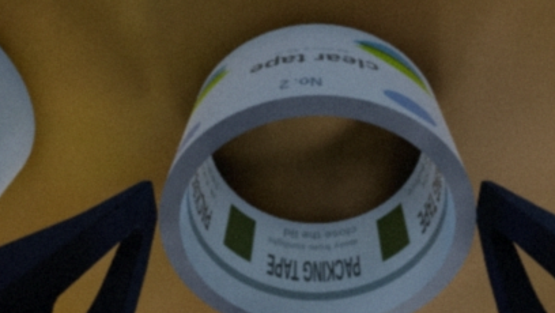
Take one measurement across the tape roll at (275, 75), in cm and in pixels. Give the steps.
Actual size ≈ 8.1 cm
Opposite edges: (179, 146), (475, 217)
Size in pixels = √((475 − 179)² + (217 − 146)²) = 304 px
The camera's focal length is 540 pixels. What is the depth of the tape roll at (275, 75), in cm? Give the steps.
Depth = focal length × actual size / size in pixels = 540 × 8.1 / 304 = 14.4 cm
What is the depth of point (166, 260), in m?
0.220
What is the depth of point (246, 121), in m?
0.133
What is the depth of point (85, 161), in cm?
19.6
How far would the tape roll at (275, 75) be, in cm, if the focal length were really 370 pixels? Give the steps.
Depth = focal length × actual size / size in pixels = 370 × 8.1 / 304 = 9.9 cm
